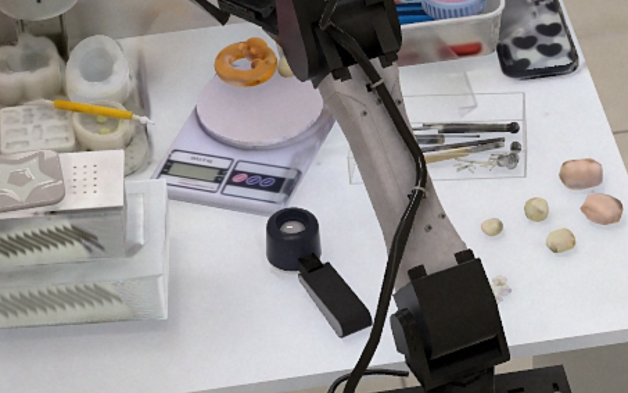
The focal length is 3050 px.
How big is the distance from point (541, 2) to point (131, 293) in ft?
2.070

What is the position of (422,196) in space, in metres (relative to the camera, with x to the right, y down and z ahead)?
(0.092, 0.000, 2.597)

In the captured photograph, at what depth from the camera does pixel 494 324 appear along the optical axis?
8.564 ft

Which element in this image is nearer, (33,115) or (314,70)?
(314,70)

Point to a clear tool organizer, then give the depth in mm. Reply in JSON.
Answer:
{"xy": [499, 111], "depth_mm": 3016}

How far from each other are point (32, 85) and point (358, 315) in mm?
465

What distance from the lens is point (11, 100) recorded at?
3.051m

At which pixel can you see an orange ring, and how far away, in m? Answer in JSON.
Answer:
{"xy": [257, 54], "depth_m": 3.056}

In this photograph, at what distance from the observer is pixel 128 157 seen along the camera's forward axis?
9.798 feet

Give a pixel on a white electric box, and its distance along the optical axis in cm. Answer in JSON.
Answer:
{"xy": [78, 249], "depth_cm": 277.9}

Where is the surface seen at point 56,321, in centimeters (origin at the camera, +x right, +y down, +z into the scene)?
(-23.6, 11.4, 279.4)

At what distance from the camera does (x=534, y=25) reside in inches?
123.42

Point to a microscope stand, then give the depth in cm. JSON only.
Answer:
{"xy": [39, 11], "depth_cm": 290.0}

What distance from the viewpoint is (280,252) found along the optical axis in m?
2.839

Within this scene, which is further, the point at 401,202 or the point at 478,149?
the point at 478,149

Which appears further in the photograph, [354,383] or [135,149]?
[135,149]

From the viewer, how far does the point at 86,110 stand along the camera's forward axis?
2996 mm

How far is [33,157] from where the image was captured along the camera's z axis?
2794 mm

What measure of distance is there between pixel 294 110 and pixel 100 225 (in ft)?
1.065

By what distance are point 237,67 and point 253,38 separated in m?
0.034

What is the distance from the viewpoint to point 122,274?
2773mm
